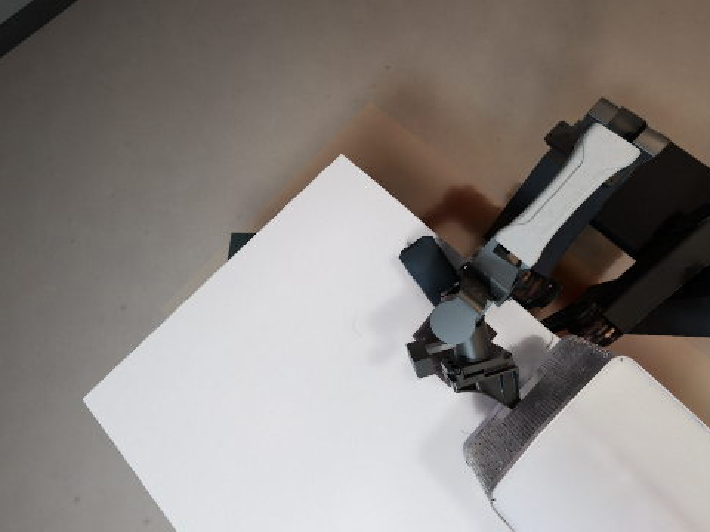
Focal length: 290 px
What's the depth of the point at [358, 531] in this frame? Answer in centimetres. A rough figure will do.
roughly 54 cm
Does the point at [366, 413] fall at a range of less than 30 cm from the camera?
no
what is distance of the point at [583, 277] to the camera
Answer in centimetres. A rough figure will do.
roughly 119 cm
How far does the camera sit from the point at [681, 132]? Answer in centimetres. A rough figure will do.
roughly 121 cm
